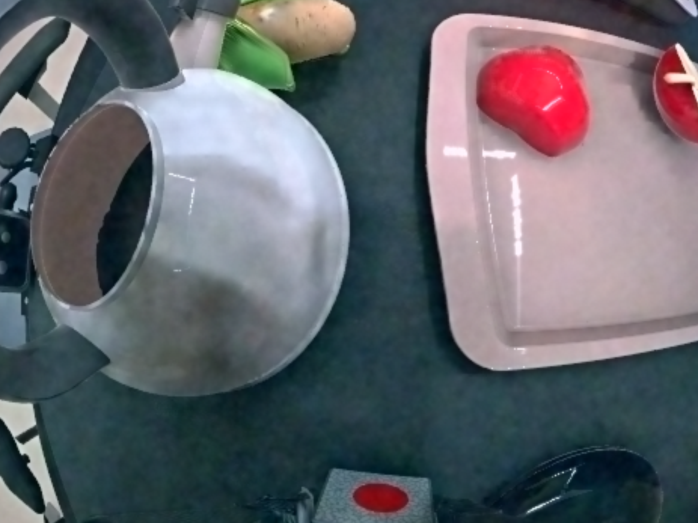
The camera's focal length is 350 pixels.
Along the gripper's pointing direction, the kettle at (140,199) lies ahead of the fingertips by 1.9 cm.
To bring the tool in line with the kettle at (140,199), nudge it left.
